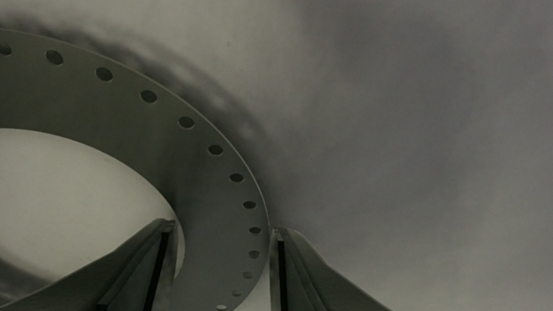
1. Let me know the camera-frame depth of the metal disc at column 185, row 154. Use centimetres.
About 12.3 cm.
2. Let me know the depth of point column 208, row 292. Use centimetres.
About 16.3 cm.
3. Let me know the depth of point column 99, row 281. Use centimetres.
About 9.0 cm.
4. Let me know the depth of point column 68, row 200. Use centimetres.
About 15.2 cm.
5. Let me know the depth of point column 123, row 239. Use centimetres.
About 16.4 cm.
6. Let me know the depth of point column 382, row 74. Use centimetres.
About 12.1 cm.
